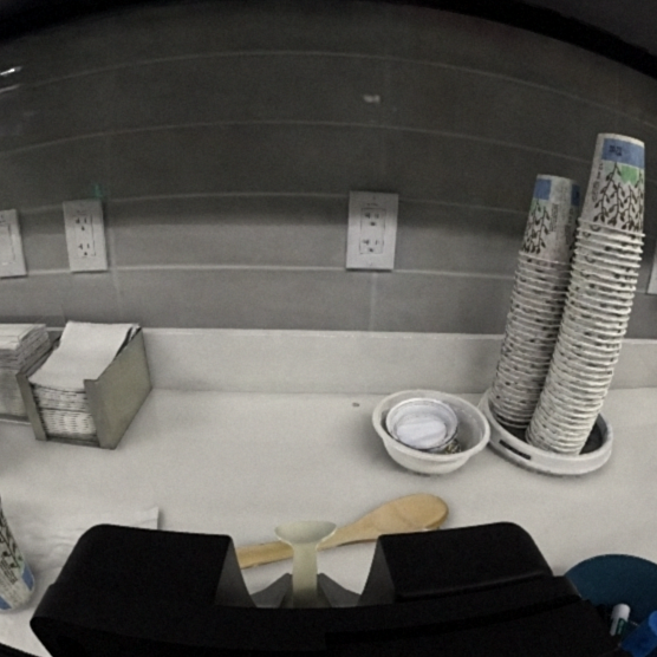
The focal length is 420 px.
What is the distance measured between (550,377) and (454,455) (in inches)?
6.82

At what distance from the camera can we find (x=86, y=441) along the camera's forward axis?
19.73 inches

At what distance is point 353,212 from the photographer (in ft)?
1.886

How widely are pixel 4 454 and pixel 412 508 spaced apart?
0.562 m

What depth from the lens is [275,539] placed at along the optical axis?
392 millimetres

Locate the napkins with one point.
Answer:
(50,418)

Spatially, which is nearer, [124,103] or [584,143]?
[124,103]

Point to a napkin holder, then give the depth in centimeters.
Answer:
(115, 402), 50.9 centimeters

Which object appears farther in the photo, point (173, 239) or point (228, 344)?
point (228, 344)

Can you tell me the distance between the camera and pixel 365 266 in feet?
1.991

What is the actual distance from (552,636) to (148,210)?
639 millimetres

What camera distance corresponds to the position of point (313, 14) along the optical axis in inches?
18.30

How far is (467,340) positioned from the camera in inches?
25.39

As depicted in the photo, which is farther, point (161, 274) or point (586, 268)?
point (161, 274)

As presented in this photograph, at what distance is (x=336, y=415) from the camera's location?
0.613 metres

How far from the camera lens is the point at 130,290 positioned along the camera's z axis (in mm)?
606

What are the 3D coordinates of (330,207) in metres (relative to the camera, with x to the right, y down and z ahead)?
(0.003, -0.173, 0.576)

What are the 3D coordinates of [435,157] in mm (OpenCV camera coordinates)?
(154, -247, 553)

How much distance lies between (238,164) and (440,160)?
0.288m
